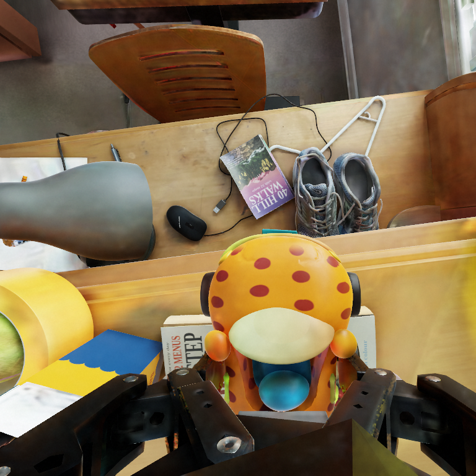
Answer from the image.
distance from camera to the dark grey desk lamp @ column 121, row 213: 29 cm.
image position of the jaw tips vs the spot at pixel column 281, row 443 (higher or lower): Higher.
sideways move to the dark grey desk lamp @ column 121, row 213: 17 cm left.
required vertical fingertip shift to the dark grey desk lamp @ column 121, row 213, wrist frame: 11 cm up.
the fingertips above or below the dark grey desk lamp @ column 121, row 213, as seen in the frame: Below.
